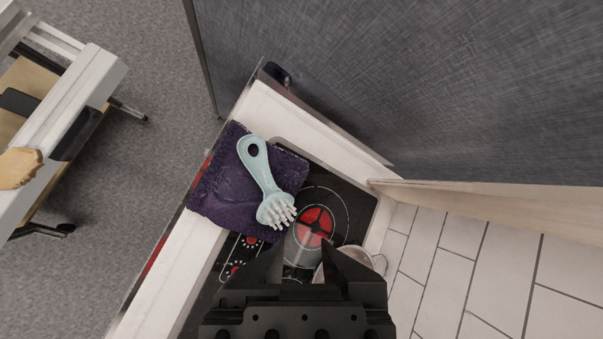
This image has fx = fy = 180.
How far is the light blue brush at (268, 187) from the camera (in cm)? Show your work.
True size ≈ 10.2 cm
Opposite edges: (253, 133), (281, 230)
Size in the image = √((281 − 253)² + (230 − 133)²) = 101 px
Depth = focal length × true size / size in the image = 180 × 10.2 / 101 = 18.2 cm
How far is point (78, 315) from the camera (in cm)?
60.9
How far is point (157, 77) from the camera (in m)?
0.693
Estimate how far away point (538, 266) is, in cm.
15.0
